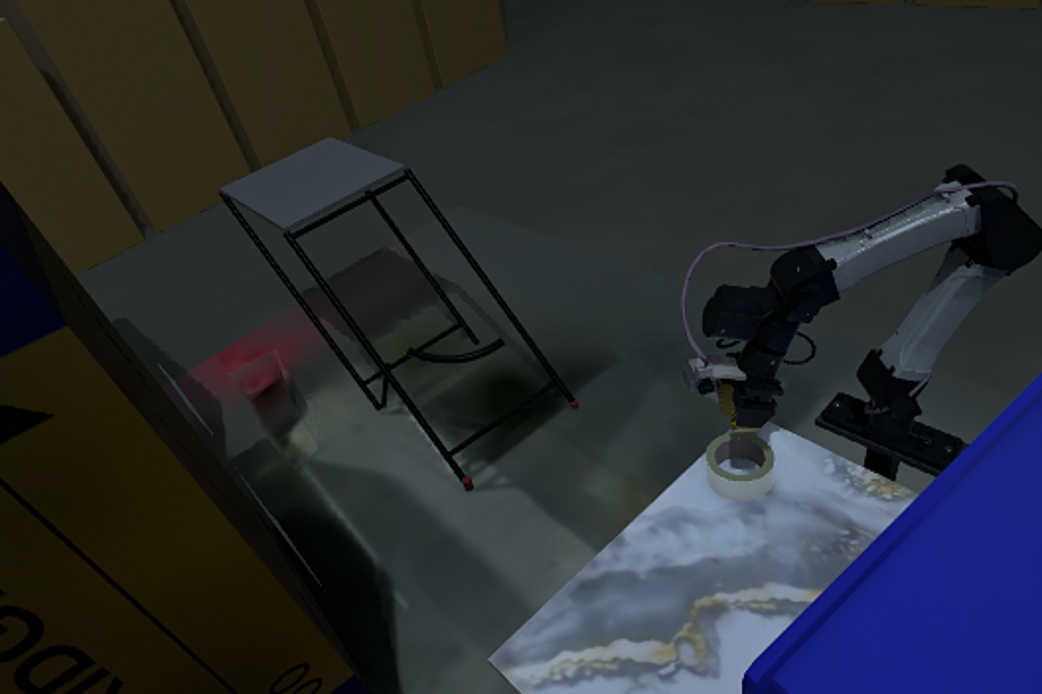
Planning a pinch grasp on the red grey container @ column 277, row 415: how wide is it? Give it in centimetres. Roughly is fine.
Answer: For the red grey container @ column 277, row 415, the width is 19 centimeters.
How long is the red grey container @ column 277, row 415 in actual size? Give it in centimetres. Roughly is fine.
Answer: Measured end to end, the red grey container @ column 277, row 415 is approximately 40 centimeters.
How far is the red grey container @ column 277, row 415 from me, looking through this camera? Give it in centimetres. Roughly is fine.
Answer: The camera's distance to the red grey container @ column 277, row 415 comes out to 231 centimeters.
